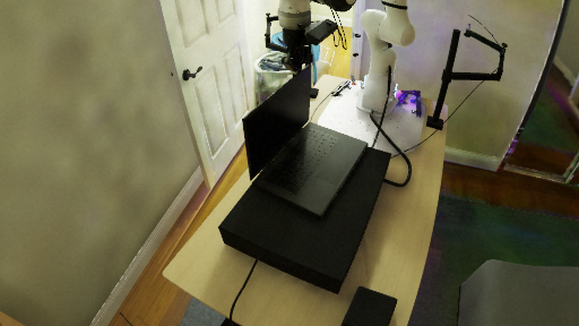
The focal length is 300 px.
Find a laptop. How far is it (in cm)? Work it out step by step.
Pixel: (316, 169)
Edge pixels: (263, 101), (337, 193)
Span in the image = sqrt((337 - 263)^2 + (193 - 101)^2) = 118 px
Physical span: about 32.8 cm
Distance from the camera = focal length * physical span / span in the image = 300 * 32.8 / 118 = 83.4 cm
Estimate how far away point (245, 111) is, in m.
2.410
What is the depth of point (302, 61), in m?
0.892
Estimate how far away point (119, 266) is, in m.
1.474
